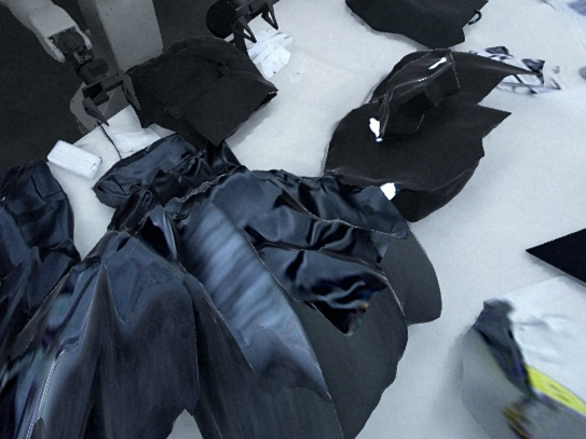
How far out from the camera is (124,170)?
120.8cm

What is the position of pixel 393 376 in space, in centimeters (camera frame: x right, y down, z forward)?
(18.8, 29.6, 81.7)

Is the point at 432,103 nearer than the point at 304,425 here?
No

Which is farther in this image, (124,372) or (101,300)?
(101,300)

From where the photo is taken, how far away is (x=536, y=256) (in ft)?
3.853

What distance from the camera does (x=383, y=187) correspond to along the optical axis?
43.92 inches

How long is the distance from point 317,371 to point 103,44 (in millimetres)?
1316

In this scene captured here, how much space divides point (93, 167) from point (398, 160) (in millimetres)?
865

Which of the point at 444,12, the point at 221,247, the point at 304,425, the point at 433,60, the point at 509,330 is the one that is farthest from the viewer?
the point at 444,12

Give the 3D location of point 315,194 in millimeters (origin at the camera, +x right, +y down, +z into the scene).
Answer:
(56, -62, 1091)

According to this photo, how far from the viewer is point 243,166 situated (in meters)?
1.064

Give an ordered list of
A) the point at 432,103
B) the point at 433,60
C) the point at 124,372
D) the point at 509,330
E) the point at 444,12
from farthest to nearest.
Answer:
the point at 444,12 → the point at 433,60 → the point at 432,103 → the point at 509,330 → the point at 124,372

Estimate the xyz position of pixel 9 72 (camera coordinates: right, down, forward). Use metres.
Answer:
(-1.612, -0.833, 2.416)

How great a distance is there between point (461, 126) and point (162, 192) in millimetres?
840

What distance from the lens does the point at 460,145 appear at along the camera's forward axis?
1187 millimetres

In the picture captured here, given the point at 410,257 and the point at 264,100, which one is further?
the point at 264,100

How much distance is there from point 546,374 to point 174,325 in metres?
0.834

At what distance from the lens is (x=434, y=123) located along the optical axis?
1.255 m

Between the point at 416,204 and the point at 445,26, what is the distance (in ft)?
2.598

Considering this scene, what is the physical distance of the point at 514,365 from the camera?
987mm

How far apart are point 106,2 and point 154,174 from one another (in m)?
0.547

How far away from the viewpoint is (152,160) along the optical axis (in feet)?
4.067

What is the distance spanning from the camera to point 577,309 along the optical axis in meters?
1.131
